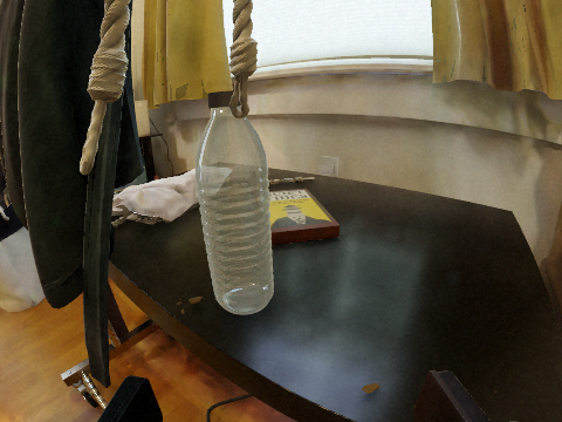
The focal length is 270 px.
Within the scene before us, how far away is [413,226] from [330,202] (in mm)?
175

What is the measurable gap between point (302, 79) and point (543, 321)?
1078 mm

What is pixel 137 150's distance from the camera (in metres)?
0.13

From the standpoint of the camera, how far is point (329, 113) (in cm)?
100.6

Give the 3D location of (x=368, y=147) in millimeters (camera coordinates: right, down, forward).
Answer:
(336, -246, 995)

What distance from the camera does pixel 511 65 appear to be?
19.86 inches

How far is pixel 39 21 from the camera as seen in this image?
0.288 ft

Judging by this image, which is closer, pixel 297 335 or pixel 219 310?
pixel 297 335

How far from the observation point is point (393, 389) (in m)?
0.16

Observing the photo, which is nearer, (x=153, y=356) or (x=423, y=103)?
(x=153, y=356)

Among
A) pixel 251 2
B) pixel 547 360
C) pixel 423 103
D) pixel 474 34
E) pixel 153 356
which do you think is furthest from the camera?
pixel 423 103

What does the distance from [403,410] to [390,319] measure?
100 mm

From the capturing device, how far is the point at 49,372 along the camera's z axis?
52.0 cm

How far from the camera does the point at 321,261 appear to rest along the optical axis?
33.8 centimetres

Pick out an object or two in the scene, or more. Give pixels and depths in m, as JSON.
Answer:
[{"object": "beige rope", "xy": [109, 88], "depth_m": 0.083}, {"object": "water bottle", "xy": [238, 238], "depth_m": 0.212}, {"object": "white cloth", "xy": [153, 204], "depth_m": 0.433}, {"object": "clothing rack", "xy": [75, 378], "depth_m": 0.447}]

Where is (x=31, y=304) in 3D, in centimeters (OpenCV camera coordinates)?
(-105.5, 39.2, 76.0)

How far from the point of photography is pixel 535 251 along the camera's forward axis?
2.319 ft

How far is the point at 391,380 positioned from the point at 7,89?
16.64 inches
